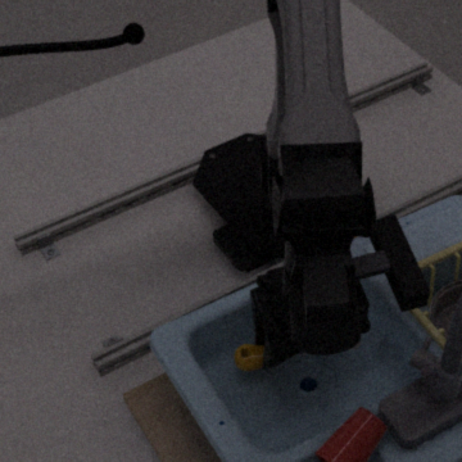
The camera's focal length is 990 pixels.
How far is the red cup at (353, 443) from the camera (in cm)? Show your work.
Real span ≈ 3.6 cm
Opposite edges: (338, 428), (368, 458)
Apparent span = √((368 - 338)² + (458 - 428)²) = 42 px
Distance = focal length · real span / apparent span = 990 · 3.6 / 42 = 84.9 cm
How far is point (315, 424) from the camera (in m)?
0.979
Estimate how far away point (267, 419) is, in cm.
98.3
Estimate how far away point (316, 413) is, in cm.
98.8
